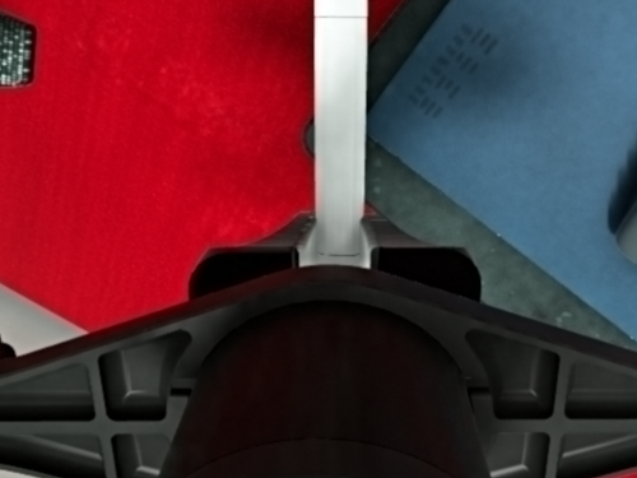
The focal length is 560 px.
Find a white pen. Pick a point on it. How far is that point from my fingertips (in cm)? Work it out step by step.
Where the fingertips would meet: at (339, 242), depth: about 20.2 cm
White pen: at (338, 189), depth: about 18.1 cm
Ahead = object depth - fingertip depth = 18.1 - 20.2 = -2.1 cm
Right of the fingertips: about 0.0 cm
Down from the fingertips: about -1.9 cm
Distance = sqrt(ahead^2 + right^2 + down^2) = sqrt((-2.1)^2 + 0.0^2 + (-1.9)^2) = 2.8 cm
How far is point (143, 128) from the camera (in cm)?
37.0
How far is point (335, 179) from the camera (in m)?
0.18
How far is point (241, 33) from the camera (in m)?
0.32
